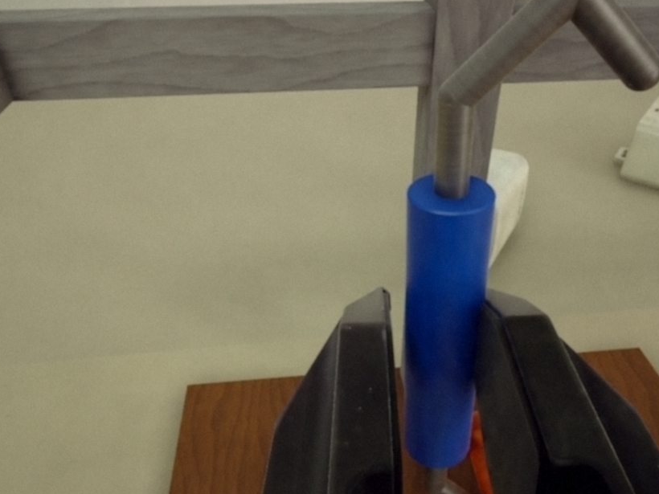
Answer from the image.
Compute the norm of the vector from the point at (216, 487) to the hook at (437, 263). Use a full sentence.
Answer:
distance from the point at (216, 487) to the hook at (437, 263) is roughly 4.5 in
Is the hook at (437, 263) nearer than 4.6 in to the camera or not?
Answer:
yes
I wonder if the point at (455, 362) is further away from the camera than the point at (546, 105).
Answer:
no
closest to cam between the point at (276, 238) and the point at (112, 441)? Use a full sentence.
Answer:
Looking at the point at (276, 238) and the point at (112, 441), what sits nearer the lens is the point at (112, 441).
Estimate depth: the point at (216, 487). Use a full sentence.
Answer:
As far as I can tell, the point at (216, 487) is 6.5 in from the camera.
